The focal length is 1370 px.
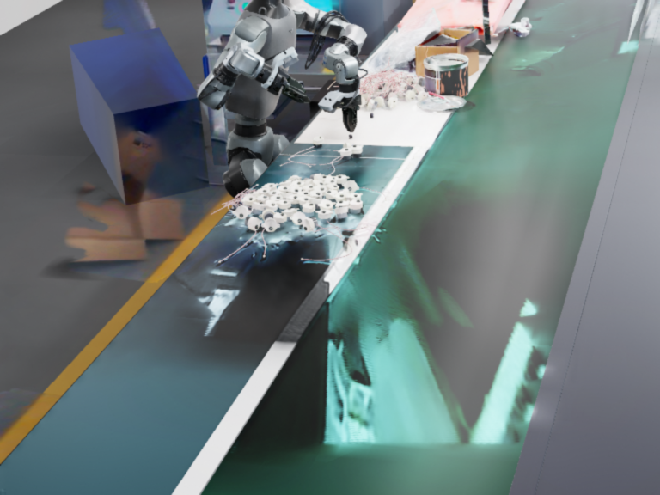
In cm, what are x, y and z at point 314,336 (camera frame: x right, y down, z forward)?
(-3.1, 17.5, 270.6)

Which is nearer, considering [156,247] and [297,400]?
[297,400]

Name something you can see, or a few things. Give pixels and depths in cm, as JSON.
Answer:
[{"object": "metal can", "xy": [442, 68], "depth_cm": 399.4}, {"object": "round shallow container", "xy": [434, 102], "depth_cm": 400.1}]

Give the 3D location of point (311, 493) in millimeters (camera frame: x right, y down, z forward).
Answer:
(-30, 395, 2203)

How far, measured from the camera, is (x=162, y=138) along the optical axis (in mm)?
5398

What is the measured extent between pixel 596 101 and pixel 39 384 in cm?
184.3

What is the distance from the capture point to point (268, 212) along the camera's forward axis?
10.582 feet

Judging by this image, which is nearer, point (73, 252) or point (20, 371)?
point (20, 371)

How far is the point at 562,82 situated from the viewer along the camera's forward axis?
13.512 ft

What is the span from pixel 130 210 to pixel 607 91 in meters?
2.120

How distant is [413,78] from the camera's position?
13.668 ft

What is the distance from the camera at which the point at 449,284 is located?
2886mm

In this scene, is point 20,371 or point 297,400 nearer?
point 297,400

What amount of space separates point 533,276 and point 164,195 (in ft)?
9.258

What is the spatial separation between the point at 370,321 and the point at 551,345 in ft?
1.206

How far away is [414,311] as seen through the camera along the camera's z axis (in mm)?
2778

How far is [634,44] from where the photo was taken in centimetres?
444.9

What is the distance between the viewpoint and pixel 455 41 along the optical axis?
13.862 feet
